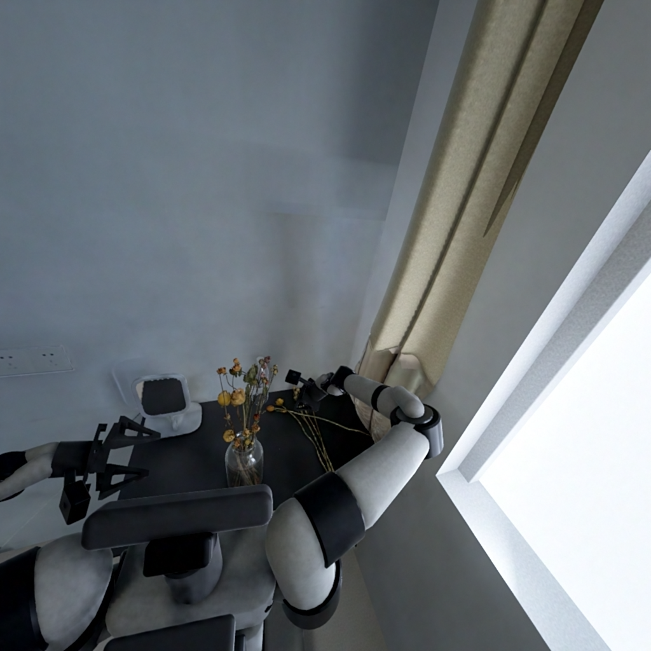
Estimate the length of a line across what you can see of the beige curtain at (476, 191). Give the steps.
Real size ~ 17.2 cm
Edge pixels: (424, 174), (511, 203)
Apparent size = sqrt((511 - 424)**2 + (203 - 174)**2) = 92 px
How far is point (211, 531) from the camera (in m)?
0.275
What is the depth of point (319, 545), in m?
0.304
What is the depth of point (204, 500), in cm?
28.4
